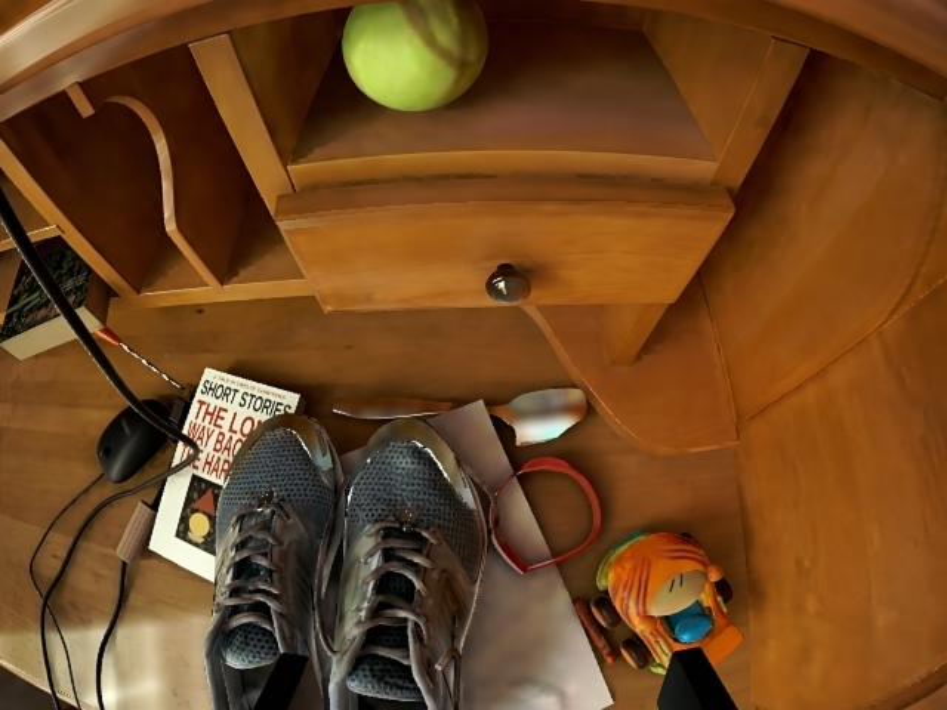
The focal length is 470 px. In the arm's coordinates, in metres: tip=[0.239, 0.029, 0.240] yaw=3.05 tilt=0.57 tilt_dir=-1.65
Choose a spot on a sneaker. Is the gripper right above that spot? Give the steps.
Sneaker: pixel (406, 598)
Spot straight below the gripper: (482, 593)
Gap right in the image ≈ -0.045 m
Gap up in the image ≈ 0.003 m
Image right, in the arm's axes = (cos(yaw), sin(yaw)) = (cos(3.05), sin(3.05)) = (-0.996, 0.091)
Image up, in the arm's axes = (-sin(yaw), cos(yaw)) = (-0.091, -0.996)
Move = gap right · image right + gap up · image up = -0.045 · (-0.996, 0.091) + 0.003 · (-0.091, -0.996) = (0.045, -0.007) m
Target = tip + move = (0.239, 0.029) + (0.045, -0.007) = (0.284, 0.022) m
Length of the move = √(0.045² + (-0.007)²) = 0.046 m
Lined up (within 0.02 m)? 0.046 ≥ 0.02, so no
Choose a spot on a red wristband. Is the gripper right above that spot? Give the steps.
Red wristband: pixel (511, 555)
Spot straight below the gripper: (482, 593)
Gap right in the image ≈ 0.021 m
Gap up in the image ≈ 0.030 m
Image right, in the arm's axes = (cos(yaw), sin(yaw)) = (cos(3.05), sin(3.05)) = (-0.996, 0.091)
Image up, in the arm's axes = (-sin(yaw), cos(yaw)) = (-0.091, -0.996)
Move = gap right · image right + gap up · image up = 0.021 · (-0.996, 0.091) + 0.030 · (-0.091, -0.996) = (-0.024, -0.028) m
Target = tip + move = (0.239, 0.029) + (-0.024, -0.028) = (0.215, 0.001) m
Length of the move = √((-0.024)² + (-0.028)²) = 0.037 m
Lined up (within 0.02 m)? 0.037 ≥ 0.02, so no
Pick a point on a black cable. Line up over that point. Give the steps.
Black cable: pixel (11, 227)
Spot straight below the gripper: (482, 593)
Gap right in the image ≈ -0.152 m
Gap up in the image ≈ 0.106 m
Image right, in the arm's axes = (cos(yaw), sin(yaw)) = (cos(3.05), sin(3.05)) = (-0.996, 0.091)
Image up, in the arm's axes = (-sin(yaw), cos(yaw)) = (-0.091, -0.996)
Move = gap right · image right + gap up · image up = -0.152 · (-0.996, 0.091) + 0.106 · (-0.091, -0.996) = (0.142, -0.119) m
Target = tip + move = (0.239, 0.029) + (0.142, -0.119) = (0.381, -0.090) m
Length of the move = √(0.142² + (-0.119)²) = 0.185 m
Lined up to begin with (within 0.02 m)? 0.185 ≥ 0.02, so no
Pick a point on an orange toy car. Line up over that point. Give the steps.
Orange toy car: pixel (684, 583)
Spot straight below the gripper: (482, 593)
Gap right in the image ≈ 0.138 m
Gap up in the image ≈ 0.001 m
Image right, in the arm's axes = (cos(yaw), sin(yaw)) = (cos(3.05), sin(3.05)) = (-0.996, 0.091)
Image up, in the arm's axes = (-sin(yaw), cos(yaw)) = (-0.091, -0.996)
Move = gap right · image right + gap up · image up = 0.138 · (-0.996, 0.091) + 0.001 · (-0.091, -0.996) = (-0.138, 0.012) m
Target = tip + move = (0.239, 0.029) + (-0.138, 0.012) = (0.101, 0.041) m
Length of the move = √((-0.138)² + 0.012²) = 0.139 m
Lined up to begin with (within 0.02 m)? 0.139 ≥ 0.02, so no
